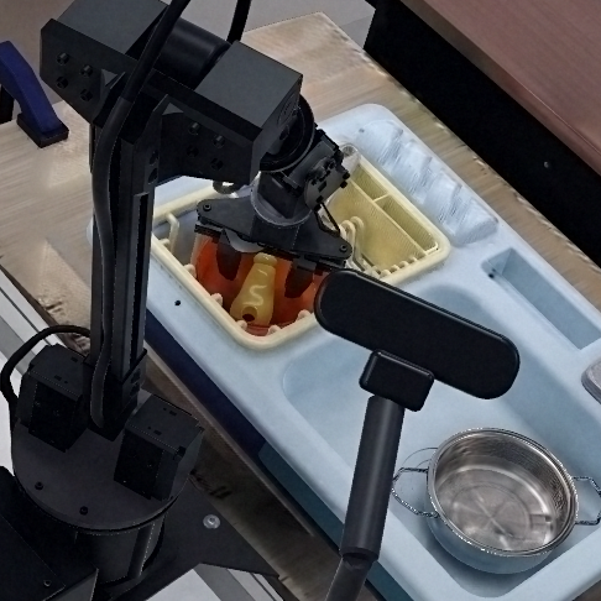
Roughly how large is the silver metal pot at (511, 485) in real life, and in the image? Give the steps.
Real size ~ 9.9 cm
Edge pixels: (444, 441), (553, 548)
Apparent size = sqrt((553 - 444)**2 + (548 - 441)**2) = 153 px
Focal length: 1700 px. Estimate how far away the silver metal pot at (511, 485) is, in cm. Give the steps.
Distance = focal length * real size / apparent size = 1700 * 9.9 / 153 = 110.0 cm
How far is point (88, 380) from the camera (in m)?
0.881
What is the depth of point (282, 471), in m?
1.080
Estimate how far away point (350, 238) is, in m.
1.188
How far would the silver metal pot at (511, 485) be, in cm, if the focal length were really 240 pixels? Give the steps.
Distance = focal length * real size / apparent size = 240 * 9.9 / 153 = 15.5 cm
